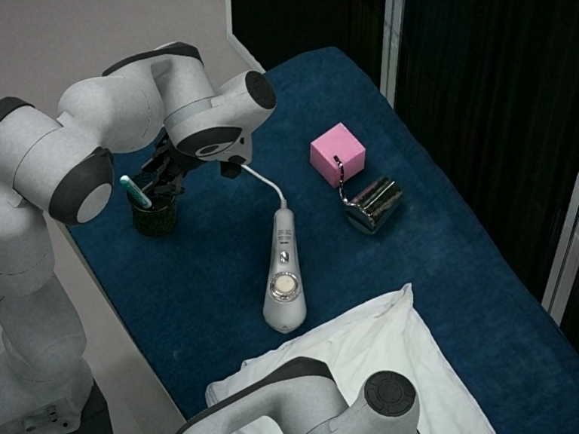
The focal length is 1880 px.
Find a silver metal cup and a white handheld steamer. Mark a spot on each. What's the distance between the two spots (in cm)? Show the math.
Silver metal cup: at (371, 216), depth ≈ 326.1 cm
White handheld steamer: at (280, 318), depth ≈ 318.9 cm
Gap in the image plane ≈ 23.3 cm
Depth gap = 326.1 - 318.9 = 7.2 cm
Distance = sqrt(gap in the image plane^2 + depth gap^2) = sqrt(23.3^2 + 7.2^2) = 24.4 cm
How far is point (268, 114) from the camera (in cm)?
296.8
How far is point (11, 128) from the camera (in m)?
2.59
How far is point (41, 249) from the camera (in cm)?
267.1
